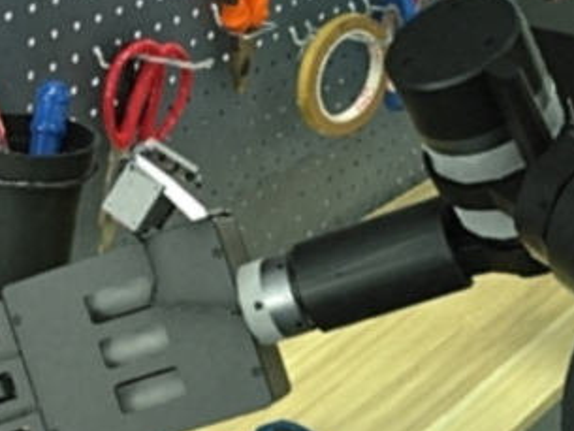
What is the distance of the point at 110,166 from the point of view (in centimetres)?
130.1

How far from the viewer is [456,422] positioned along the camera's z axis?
1396 millimetres

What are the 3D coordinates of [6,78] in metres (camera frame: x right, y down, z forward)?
(-0.195, -0.096, 1.192)

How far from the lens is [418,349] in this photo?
1.502 meters

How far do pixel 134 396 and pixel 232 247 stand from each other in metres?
0.099

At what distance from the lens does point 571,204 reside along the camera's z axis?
2.460 ft

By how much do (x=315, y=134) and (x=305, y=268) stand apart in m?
0.722

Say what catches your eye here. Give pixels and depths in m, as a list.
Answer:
- tan brown tape (309, 113): 1.483 m
- red-handled scissors (134, 108): 1.281 m

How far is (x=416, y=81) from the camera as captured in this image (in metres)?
0.797

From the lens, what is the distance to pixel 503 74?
773 millimetres

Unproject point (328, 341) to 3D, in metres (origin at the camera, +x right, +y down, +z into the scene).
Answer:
(0.036, 0.110, 1.498)

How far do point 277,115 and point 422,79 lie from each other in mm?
743

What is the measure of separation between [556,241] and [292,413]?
656 millimetres

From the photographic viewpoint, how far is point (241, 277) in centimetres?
91.1

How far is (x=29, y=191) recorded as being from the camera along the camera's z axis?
1.097m
